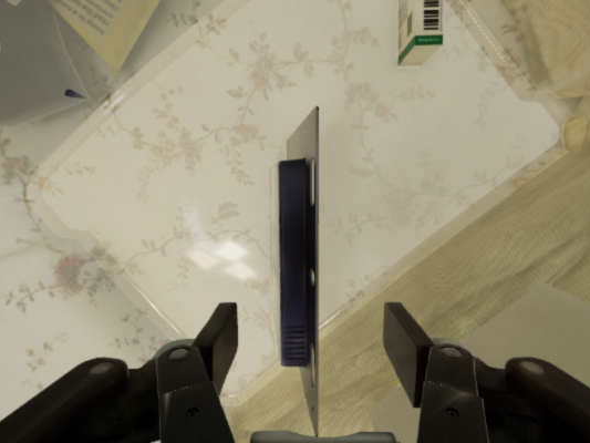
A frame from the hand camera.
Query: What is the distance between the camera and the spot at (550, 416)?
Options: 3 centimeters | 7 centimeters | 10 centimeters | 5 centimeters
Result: 7 centimeters
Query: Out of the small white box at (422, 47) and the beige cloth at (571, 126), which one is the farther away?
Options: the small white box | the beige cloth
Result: the beige cloth
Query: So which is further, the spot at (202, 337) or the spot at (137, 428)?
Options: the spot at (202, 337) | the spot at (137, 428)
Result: the spot at (202, 337)
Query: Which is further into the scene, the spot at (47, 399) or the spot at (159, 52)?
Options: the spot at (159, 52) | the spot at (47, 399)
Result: the spot at (159, 52)
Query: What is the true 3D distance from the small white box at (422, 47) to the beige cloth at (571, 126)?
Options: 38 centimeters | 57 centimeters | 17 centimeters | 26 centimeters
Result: 17 centimeters
